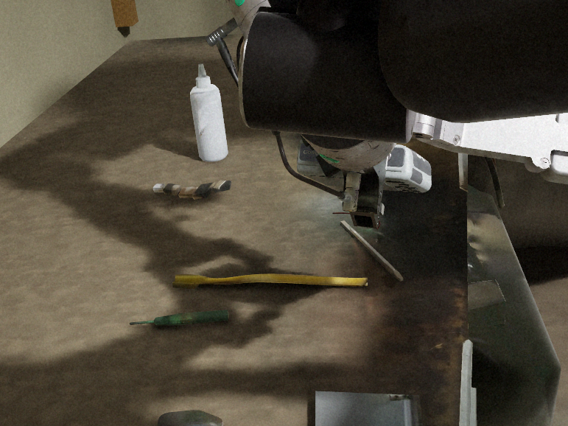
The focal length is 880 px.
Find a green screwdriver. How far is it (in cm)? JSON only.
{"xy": [190, 318], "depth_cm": 81.1}
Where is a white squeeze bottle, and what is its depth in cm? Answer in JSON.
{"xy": [212, 126], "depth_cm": 114.9}
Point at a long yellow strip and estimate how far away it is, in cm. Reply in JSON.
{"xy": [193, 284], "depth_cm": 87.1}
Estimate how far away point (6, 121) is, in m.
1.482
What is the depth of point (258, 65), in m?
0.413
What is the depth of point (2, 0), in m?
1.475
